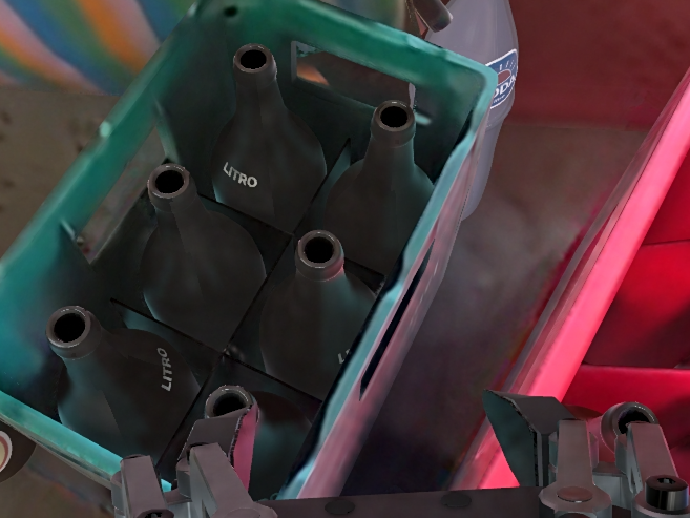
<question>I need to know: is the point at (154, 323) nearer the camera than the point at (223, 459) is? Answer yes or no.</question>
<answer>no</answer>
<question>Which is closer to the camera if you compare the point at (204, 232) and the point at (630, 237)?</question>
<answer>the point at (630, 237)</answer>
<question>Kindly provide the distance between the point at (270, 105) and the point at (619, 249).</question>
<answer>254 mm</answer>
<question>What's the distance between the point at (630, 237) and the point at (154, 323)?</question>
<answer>324 mm</answer>
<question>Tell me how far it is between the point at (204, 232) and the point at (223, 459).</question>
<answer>371 mm</answer>
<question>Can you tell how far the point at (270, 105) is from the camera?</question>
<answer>533 mm</answer>
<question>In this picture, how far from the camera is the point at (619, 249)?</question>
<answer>390 mm</answer>
